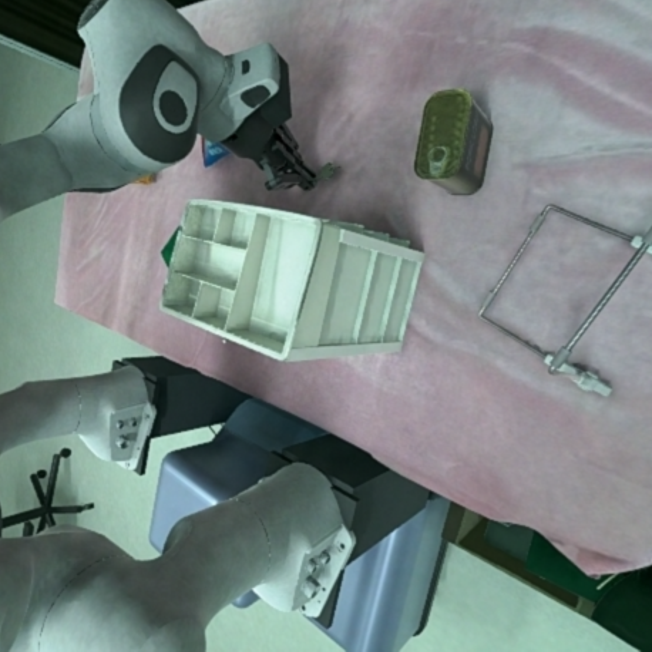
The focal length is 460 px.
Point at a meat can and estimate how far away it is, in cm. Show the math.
Pixel: (442, 155)
Endpoints: (445, 192), (463, 90)
Apparent size = √((463 − 445)² + (192 − 90)²) = 104 px
True size ≈ 11.2 cm
Depth = focal length × true size / apparent size = 460 × 11.2 / 104 = 49.5 cm
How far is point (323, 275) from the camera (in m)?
0.453
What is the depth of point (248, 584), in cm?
54.9
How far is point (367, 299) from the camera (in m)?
0.541
